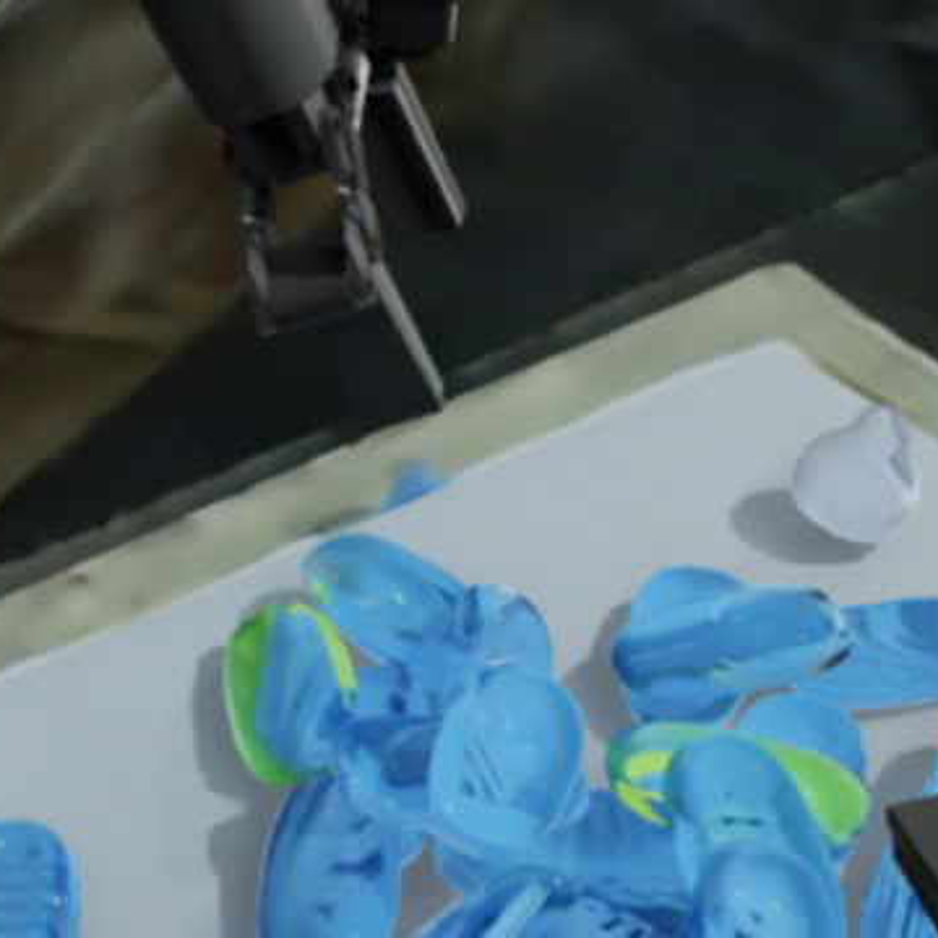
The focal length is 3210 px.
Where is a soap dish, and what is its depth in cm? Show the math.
Position in the image: (282, 733)
Edges: (226, 709), (354, 673)
Size in the image = √((354 - 226)² + (709 - 673)²) = 133 px
Real size ≈ 5.9 cm
Distance from the camera = focal length · real size / size in the image = 3210 · 5.9 / 133 = 142.4 cm
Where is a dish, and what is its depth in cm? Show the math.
Position in the image: (655, 655)
Edges: (610, 661), (846, 622)
Size in the image = √((846 - 610)² + (661 - 622)²) = 239 px
Real size ≈ 11.0 cm
Distance from the camera = focal length · real size / size in the image = 3210 · 11.0 / 239 = 147.7 cm
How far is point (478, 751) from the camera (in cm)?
136.1
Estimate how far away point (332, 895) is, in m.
1.314
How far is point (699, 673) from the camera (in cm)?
143.1
